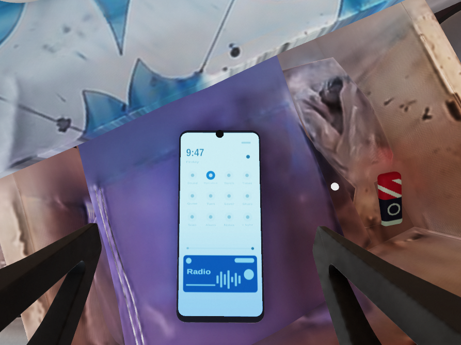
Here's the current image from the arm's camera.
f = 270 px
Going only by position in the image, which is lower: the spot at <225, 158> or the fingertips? The fingertips.
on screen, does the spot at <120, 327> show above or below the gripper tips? Below.
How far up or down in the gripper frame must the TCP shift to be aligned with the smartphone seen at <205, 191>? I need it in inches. Down: 1.9 inches.
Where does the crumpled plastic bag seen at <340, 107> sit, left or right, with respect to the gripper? Right.
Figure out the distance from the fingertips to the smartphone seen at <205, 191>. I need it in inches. 4.6 inches.
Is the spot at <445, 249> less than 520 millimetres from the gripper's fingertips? Yes.
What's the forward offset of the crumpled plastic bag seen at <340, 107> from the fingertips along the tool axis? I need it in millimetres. 169 millimetres.
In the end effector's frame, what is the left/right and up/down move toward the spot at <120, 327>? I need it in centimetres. Left: 7.8 centimetres, then down: 16.4 centimetres.
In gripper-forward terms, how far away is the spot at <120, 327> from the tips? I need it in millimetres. 66 millimetres.
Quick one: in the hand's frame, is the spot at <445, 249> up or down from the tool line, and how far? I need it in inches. Down: 4.1 inches.
